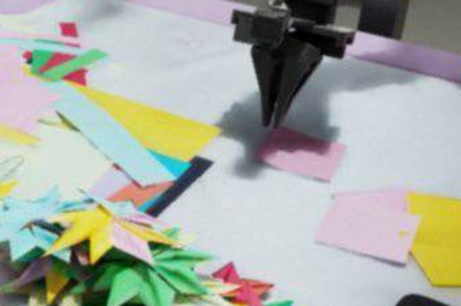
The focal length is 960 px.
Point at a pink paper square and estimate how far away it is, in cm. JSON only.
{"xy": [308, 150], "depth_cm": 90.0}
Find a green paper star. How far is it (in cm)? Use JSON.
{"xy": [127, 282], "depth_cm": 65.3}
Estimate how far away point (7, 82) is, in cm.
98.2
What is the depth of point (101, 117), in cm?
91.7
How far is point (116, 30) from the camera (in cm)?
113.2
